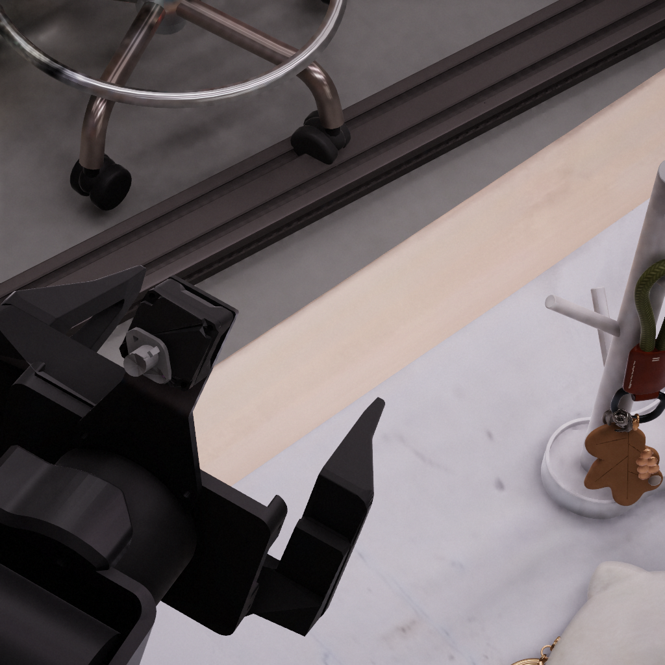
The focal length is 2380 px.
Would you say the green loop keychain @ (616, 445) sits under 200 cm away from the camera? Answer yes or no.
yes
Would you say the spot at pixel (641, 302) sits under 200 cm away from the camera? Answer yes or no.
yes
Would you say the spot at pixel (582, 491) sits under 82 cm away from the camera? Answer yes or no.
no
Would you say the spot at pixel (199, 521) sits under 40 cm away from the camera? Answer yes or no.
no
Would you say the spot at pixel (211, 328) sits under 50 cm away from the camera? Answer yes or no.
no
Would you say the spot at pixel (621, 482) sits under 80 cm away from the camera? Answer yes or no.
no
